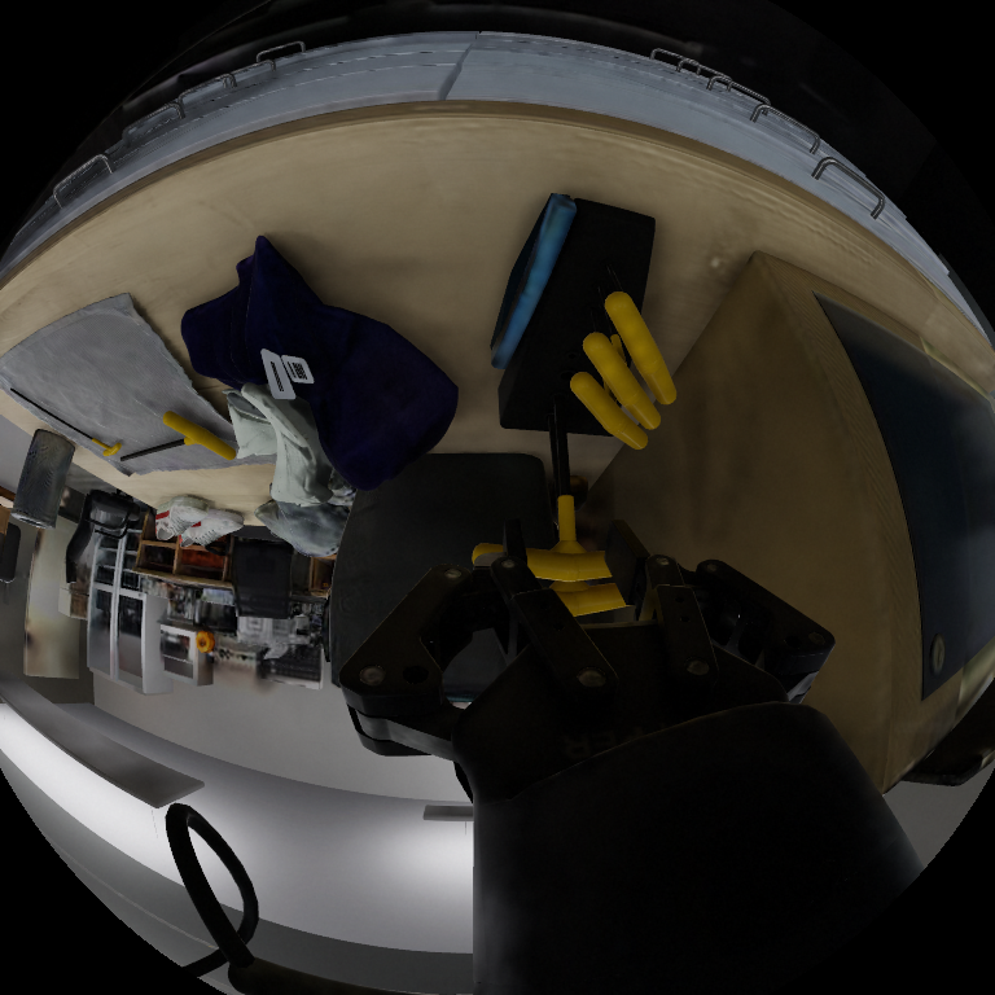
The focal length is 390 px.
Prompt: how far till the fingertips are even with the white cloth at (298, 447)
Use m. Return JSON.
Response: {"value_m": 0.098}

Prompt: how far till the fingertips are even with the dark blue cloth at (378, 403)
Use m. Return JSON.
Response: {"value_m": 0.124}

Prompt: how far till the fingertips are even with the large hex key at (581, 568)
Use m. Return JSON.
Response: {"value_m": 0.056}

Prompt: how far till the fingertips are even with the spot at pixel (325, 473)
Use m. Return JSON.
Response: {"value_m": 0.154}

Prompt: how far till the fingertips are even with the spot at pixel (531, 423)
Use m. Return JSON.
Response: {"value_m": 0.174}

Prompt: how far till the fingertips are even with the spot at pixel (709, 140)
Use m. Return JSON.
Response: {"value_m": 0.071}

